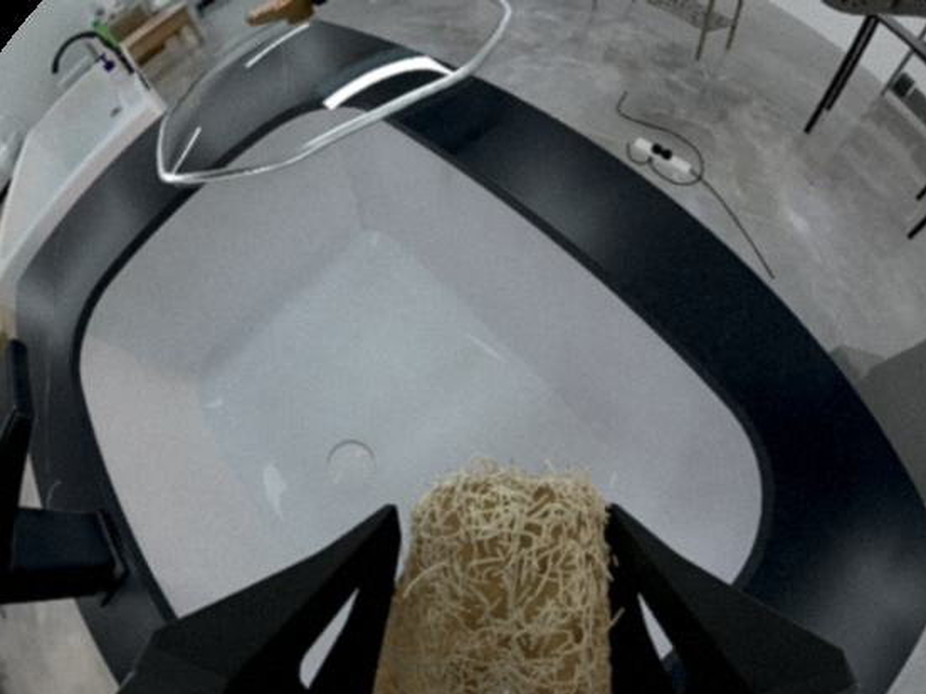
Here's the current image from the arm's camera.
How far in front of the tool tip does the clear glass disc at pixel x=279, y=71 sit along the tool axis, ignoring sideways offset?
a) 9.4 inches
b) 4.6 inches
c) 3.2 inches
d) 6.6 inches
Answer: d)
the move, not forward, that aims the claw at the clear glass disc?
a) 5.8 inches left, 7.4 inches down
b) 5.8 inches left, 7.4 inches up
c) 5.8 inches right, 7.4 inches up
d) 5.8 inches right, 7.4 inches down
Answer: b)
